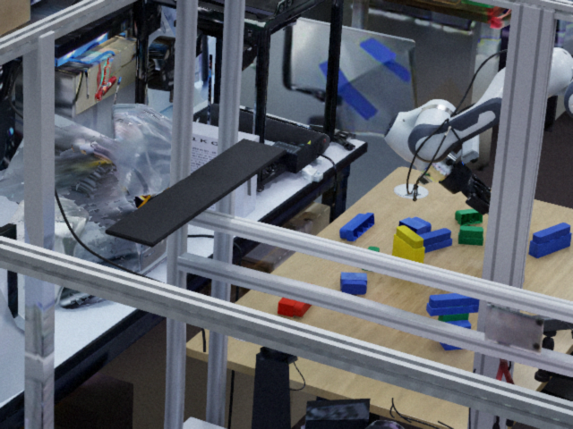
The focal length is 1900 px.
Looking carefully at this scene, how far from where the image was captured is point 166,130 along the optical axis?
14.728ft

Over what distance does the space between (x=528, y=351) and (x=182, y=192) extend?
738 mm

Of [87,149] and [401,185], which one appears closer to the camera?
[87,149]

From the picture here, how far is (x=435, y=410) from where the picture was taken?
4112 mm

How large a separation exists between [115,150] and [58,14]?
3.897ft

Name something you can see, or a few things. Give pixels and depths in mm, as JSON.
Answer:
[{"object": "green block", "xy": [467, 233], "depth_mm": 4856}, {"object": "large blue block", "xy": [539, 245], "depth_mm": 4802}, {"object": "long blue block", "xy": [358, 222], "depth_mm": 4878}, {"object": "small blue block", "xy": [353, 283], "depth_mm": 4568}]

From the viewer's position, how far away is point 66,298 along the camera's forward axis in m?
4.338

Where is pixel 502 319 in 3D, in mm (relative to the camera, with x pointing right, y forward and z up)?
(400, 3515, -195)

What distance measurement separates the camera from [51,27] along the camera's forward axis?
10.553 feet

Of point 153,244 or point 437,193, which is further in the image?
point 437,193

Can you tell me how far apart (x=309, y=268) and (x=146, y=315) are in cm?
47.2

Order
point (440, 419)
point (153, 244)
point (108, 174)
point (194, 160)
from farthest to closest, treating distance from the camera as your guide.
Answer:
point (194, 160) → point (108, 174) → point (440, 419) → point (153, 244)

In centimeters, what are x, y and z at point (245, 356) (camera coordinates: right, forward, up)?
(-9.2, 428.1, -32.0)

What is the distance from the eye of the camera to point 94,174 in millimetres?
4409

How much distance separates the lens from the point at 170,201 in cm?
365.5

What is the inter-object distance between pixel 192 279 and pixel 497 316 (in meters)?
1.222

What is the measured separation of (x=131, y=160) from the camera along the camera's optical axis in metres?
4.439

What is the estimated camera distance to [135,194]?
174.40 inches
